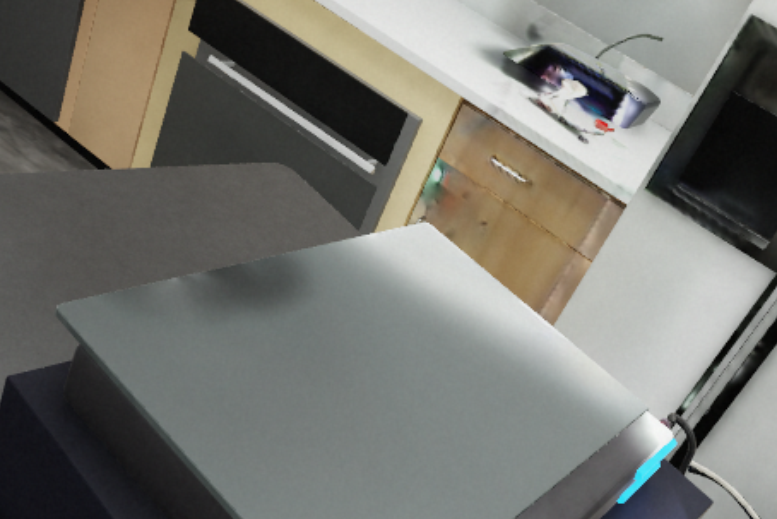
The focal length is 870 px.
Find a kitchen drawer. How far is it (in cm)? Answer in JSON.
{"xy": [538, 189], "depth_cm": 190.0}
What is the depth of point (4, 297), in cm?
65.4
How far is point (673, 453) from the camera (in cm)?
173.6
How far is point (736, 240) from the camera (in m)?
1.57
